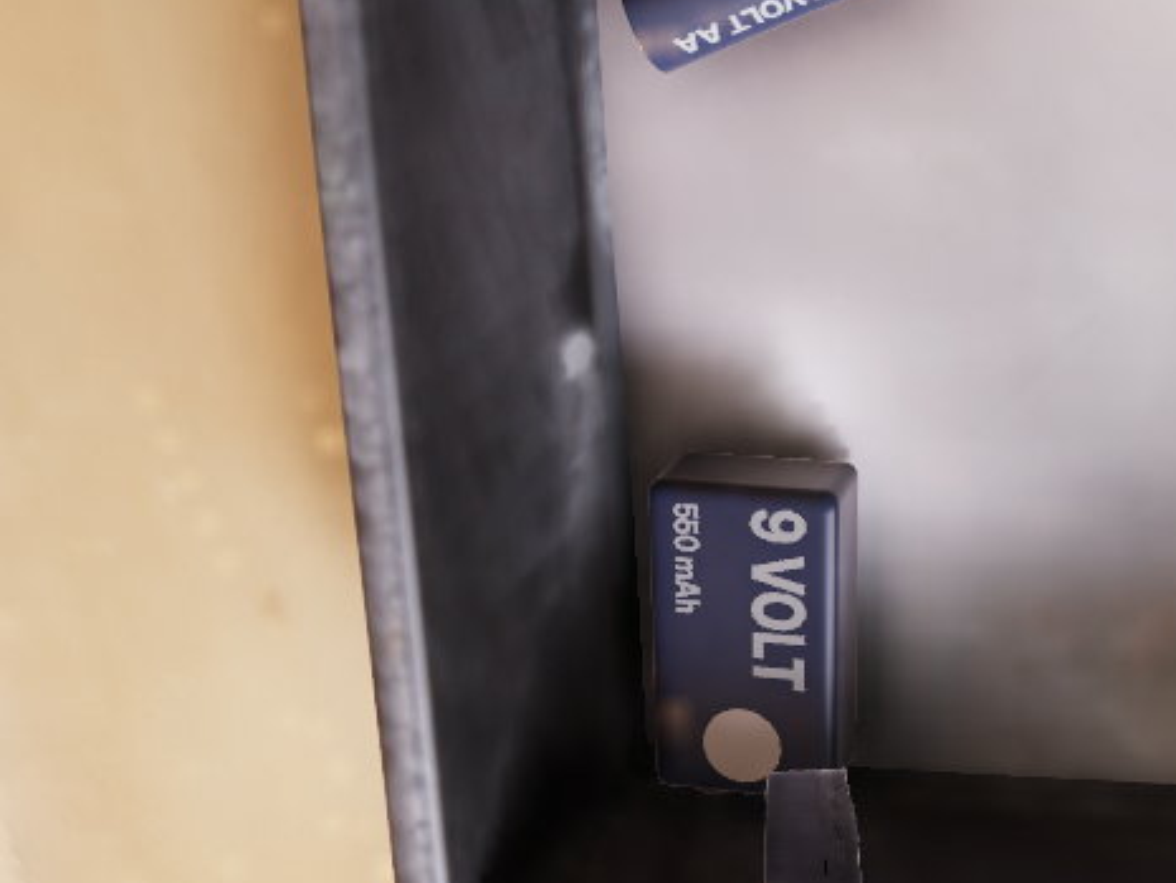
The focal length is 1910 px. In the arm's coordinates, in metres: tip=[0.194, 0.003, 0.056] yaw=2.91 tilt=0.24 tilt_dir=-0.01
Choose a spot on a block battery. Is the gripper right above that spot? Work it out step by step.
Block battery: pixel (790, 603)
Where the gripper would land: (1154, 539)
Offset right in the picture: about -0.047 m
Offset up in the picture: about -0.006 m
Picture right, in the arm's axes = (cos(yaw), sin(yaw)) = (cos(2.91), sin(2.91)) = (-0.973, 0.230)
Picture up, in the arm's axes = (-sin(yaw), cos(yaw)) = (-0.230, -0.973)
Move = offset right * picture right + offset up * picture up = -0.047 * (-0.973, 0.230) + (-0.006) * (-0.230, -0.973) = (0.047, -0.005) m
Goal = tip + move = (0.194, 0.003) + (0.047, -0.005) = (0.241, -0.002) m
Length of the move = sqrt(0.047^2 + (-0.005)^2) = 0.047 m
Lined up (within 0.02 m)? 0.047 >= 0.02, so no
